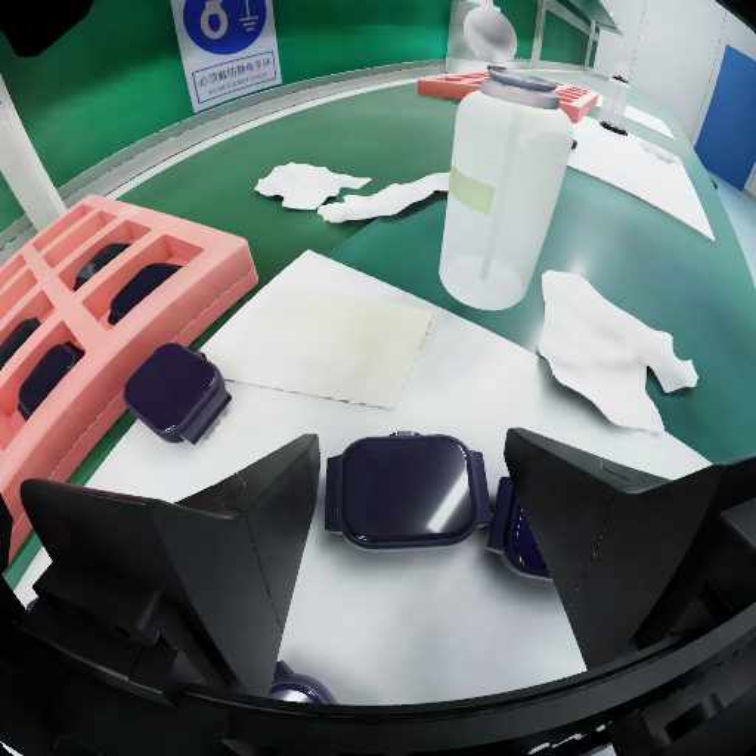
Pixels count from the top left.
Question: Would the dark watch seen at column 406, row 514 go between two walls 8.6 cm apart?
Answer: Yes

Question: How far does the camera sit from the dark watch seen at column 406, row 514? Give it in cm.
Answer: About 11.9 cm

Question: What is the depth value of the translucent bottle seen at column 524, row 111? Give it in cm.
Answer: About 10.8 cm

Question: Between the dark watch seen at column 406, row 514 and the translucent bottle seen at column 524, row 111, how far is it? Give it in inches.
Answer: About 6.3 in

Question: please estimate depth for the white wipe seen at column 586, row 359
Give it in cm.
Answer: About 17.3 cm

